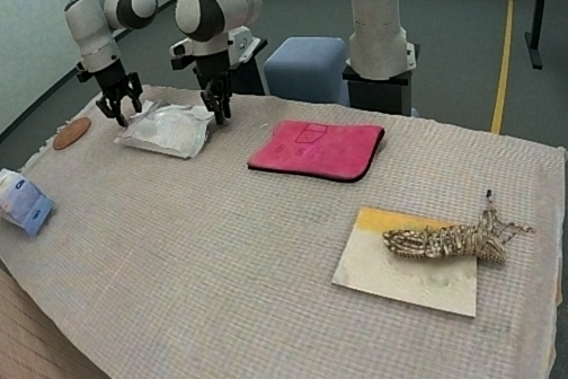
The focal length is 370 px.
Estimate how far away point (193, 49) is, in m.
0.695
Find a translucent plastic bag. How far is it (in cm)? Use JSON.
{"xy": [186, 152], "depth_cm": 78.2}
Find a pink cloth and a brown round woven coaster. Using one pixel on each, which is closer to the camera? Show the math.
Pink cloth: at (289, 141), depth ≈ 74.7 cm
Brown round woven coaster: at (81, 125), depth ≈ 101.4 cm
Comparison: 74.7 < 101.4
Closer: pink cloth
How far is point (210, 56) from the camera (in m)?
0.706
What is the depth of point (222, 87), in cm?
76.7
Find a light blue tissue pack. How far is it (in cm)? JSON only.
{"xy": [30, 205], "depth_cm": 70.1}
